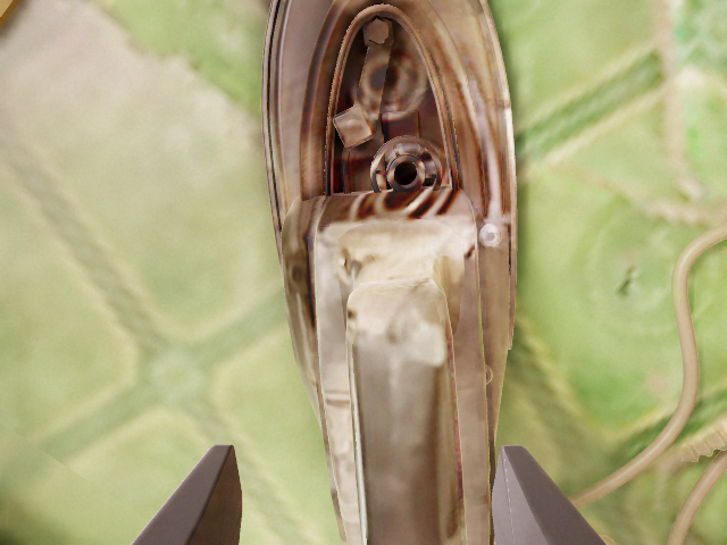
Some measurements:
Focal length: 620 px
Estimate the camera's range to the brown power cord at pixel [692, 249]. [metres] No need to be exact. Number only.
0.27
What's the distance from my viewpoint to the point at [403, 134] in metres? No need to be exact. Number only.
0.25
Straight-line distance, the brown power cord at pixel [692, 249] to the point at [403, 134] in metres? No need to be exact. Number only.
0.13
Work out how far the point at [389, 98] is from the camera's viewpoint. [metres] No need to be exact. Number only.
0.25
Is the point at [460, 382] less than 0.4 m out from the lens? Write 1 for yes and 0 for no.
1
